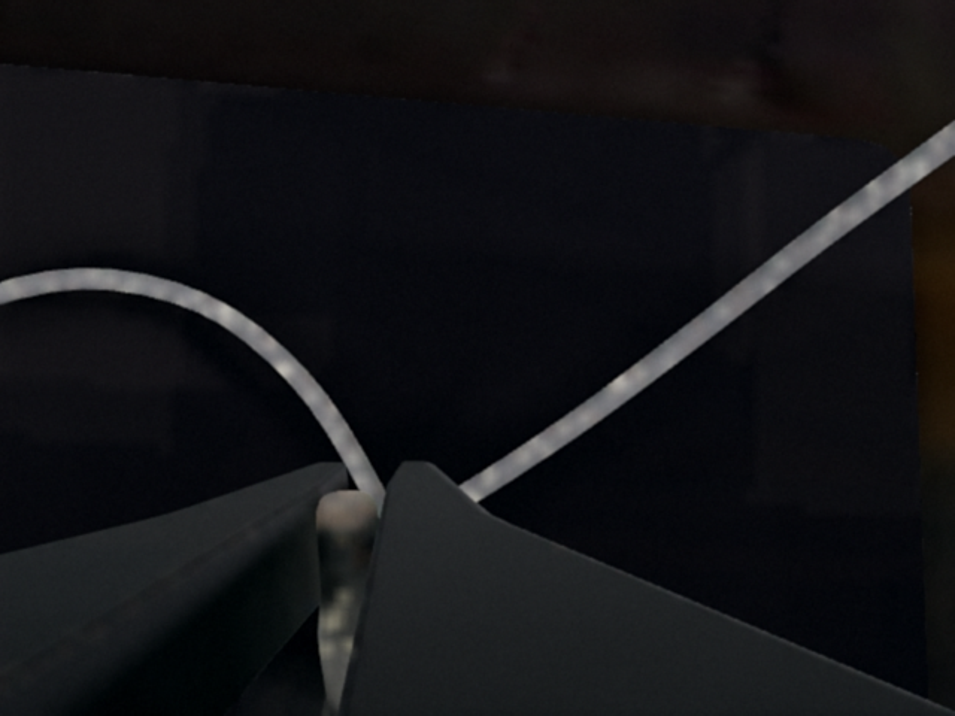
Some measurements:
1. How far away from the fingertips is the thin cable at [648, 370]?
The gap from the gripper tips to the thin cable at [648, 370] is around 63 mm.
